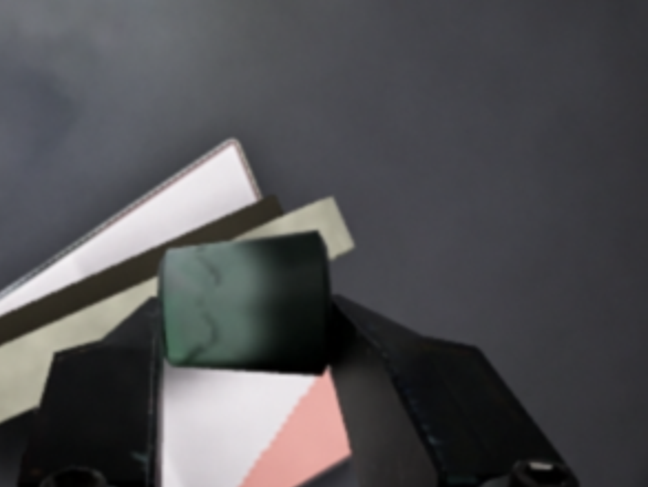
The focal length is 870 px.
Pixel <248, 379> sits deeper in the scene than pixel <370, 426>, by 13.3 centimeters.
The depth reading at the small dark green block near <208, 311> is 12.3 centimeters.
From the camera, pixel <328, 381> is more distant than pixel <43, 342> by 4.3 centimeters.
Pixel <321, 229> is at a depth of 20.8 centimeters.
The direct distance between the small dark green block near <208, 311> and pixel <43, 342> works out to 8.9 centimeters.
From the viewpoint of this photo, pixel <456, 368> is 9.7 centimeters away.
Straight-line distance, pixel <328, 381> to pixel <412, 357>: 14.3 centimeters.
